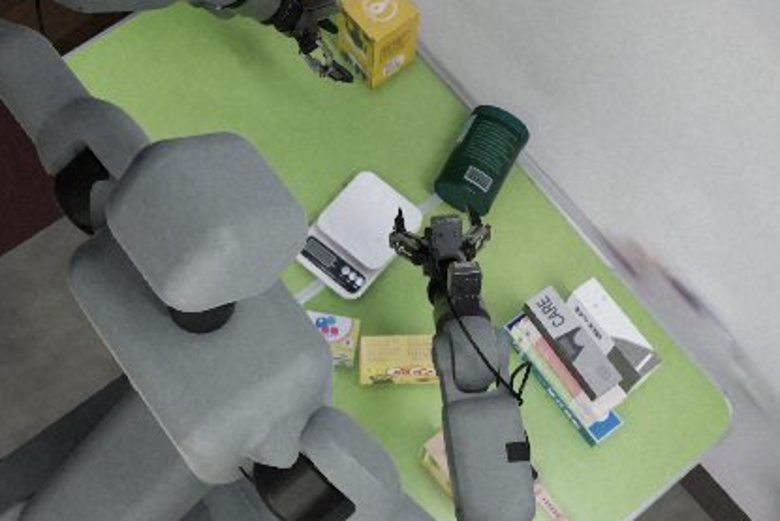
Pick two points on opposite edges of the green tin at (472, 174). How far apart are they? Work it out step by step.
Actual span: about 16.5 cm
Opposite edges: (455, 208), (502, 120)
Span in the image = sqrt((502 - 455)^2 + (208 - 120)^2) = 100 px
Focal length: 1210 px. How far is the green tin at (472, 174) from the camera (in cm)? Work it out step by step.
Depth = focal length * actual span / span in the image = 1210 * 16.5 / 100 = 199.7 cm
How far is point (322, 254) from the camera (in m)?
1.97
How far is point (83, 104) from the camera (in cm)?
140.1
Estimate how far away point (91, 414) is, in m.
2.19
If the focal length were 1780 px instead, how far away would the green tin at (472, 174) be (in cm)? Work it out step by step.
Depth = focal length * actual span / span in the image = 1780 * 16.5 / 100 = 293.7 cm
